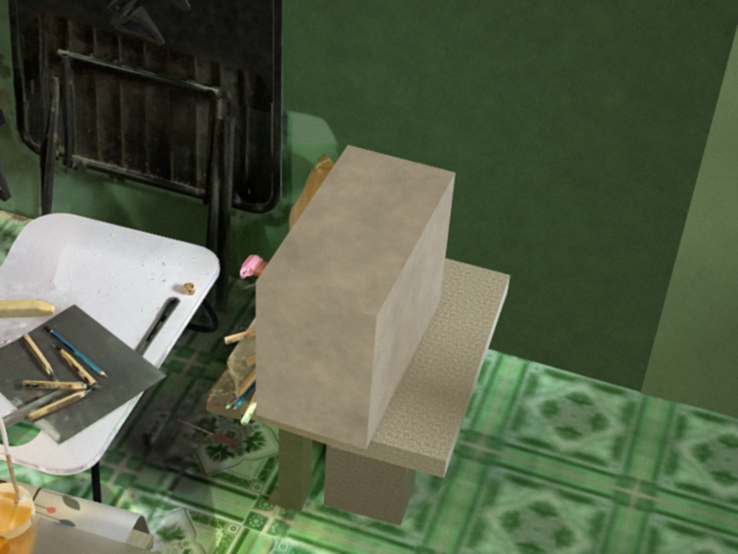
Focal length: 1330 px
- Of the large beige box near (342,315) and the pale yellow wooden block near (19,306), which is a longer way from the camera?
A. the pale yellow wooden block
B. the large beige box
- A
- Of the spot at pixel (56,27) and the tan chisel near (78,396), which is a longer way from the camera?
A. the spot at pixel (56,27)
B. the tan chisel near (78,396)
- A
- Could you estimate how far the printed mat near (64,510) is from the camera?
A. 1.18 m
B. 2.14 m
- B
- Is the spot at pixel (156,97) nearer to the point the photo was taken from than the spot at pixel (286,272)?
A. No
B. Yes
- A
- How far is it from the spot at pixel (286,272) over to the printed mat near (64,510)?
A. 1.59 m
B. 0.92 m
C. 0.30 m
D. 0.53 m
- D
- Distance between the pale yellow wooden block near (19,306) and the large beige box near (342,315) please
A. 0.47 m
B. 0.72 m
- B
